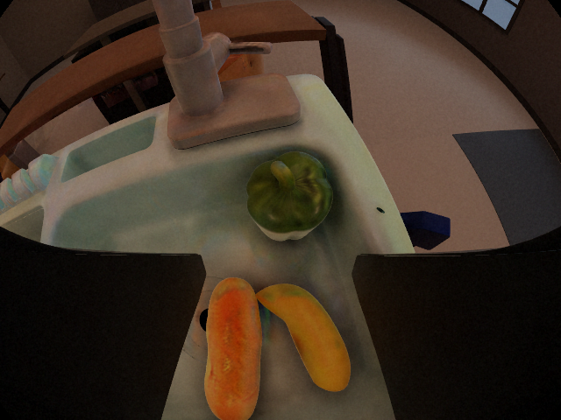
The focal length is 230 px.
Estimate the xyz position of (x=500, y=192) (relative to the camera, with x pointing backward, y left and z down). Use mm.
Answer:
(-1053, -1447, -118)

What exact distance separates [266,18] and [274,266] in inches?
11.42

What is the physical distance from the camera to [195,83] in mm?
109

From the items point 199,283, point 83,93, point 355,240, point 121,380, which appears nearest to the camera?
point 121,380

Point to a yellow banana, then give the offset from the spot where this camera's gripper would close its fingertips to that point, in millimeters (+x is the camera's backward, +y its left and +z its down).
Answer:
(314, 349), offset (-22, -19, 55)

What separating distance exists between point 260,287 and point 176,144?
107 millimetres

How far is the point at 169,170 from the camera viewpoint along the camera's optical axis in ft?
0.410

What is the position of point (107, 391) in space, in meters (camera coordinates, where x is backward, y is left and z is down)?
(-0.027, 0.034, 0.036)

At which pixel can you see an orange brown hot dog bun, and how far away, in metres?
[237,326], 0.121 metres

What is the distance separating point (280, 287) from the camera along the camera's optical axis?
133 millimetres

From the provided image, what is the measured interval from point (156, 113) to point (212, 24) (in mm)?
187

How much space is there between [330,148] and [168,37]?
0.352ft

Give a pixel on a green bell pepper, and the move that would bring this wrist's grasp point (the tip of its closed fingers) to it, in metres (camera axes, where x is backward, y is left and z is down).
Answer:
(294, 191), offset (-0.027, -0.008, -0.031)

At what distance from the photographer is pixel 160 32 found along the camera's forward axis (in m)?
0.081

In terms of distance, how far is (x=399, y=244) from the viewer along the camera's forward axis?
10.6 cm

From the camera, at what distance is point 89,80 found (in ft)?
0.630

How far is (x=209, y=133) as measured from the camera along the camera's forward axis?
0.126 m

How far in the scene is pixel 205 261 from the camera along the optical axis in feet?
0.527

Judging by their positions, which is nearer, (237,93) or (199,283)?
(199,283)

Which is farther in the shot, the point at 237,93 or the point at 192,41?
the point at 237,93
